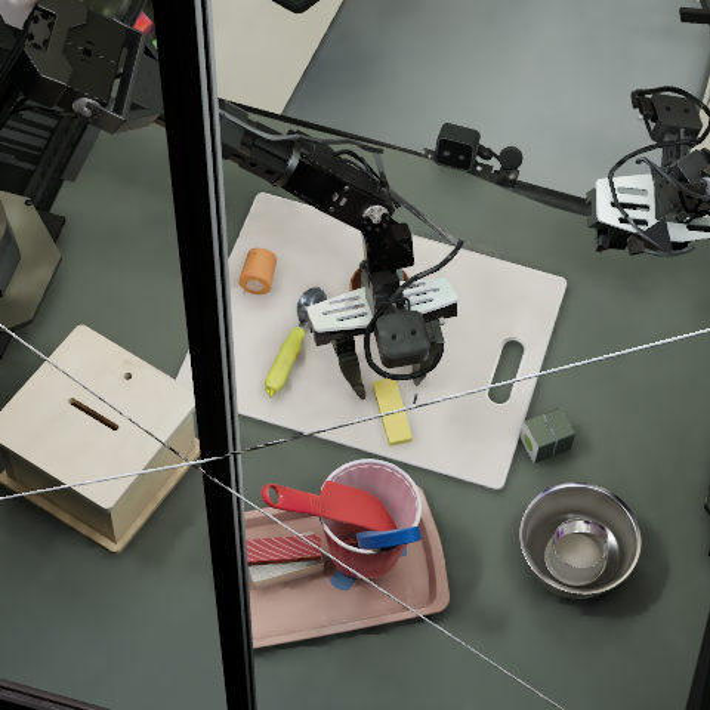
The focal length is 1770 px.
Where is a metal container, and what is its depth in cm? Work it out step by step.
Pixel: (536, 516)
Edges: (528, 564), (633, 512)
Apparent size = √((633 - 528)² + (564 - 512)²) = 117 px
Actual size ≈ 12.3 cm
Depth = focal length · actual size / apparent size = 1770 · 12.3 / 117 = 186.1 cm
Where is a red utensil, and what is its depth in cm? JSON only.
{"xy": [335, 509], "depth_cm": 168.6}
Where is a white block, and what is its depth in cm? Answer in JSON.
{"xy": [266, 571], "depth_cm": 174.3}
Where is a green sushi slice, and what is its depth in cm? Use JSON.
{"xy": [534, 431], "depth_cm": 183.2}
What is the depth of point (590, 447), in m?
1.870
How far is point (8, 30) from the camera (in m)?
2.092
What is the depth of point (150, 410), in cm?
172.6
